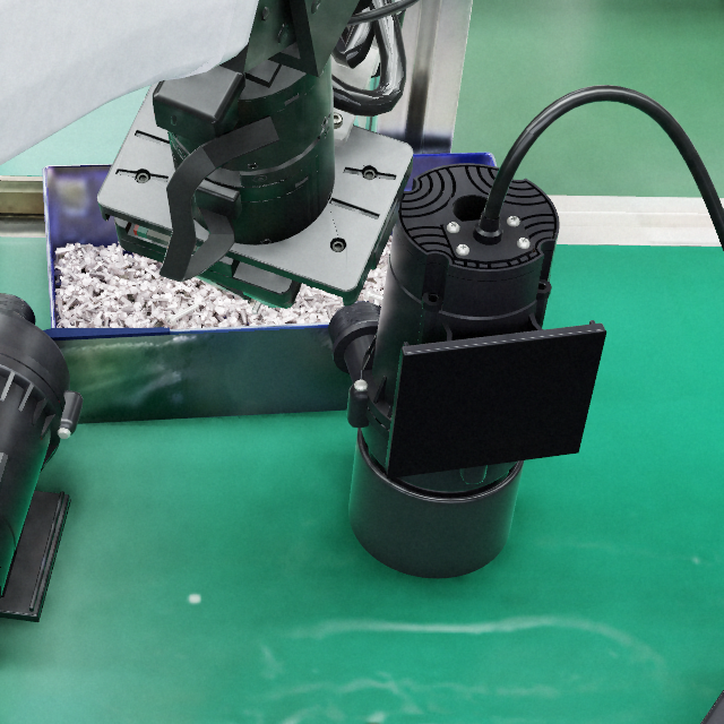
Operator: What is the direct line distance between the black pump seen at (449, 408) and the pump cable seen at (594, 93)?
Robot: about 13.6 cm
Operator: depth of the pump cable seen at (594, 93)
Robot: about 74.9 cm
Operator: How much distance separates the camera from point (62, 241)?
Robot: about 100.6 cm
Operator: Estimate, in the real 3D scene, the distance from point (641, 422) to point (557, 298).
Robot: about 9.2 cm
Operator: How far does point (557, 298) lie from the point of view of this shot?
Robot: about 102.5 cm
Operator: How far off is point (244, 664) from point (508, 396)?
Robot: about 16.6 cm
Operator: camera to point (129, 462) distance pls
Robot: about 92.1 cm
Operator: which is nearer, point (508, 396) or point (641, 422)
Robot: point (508, 396)
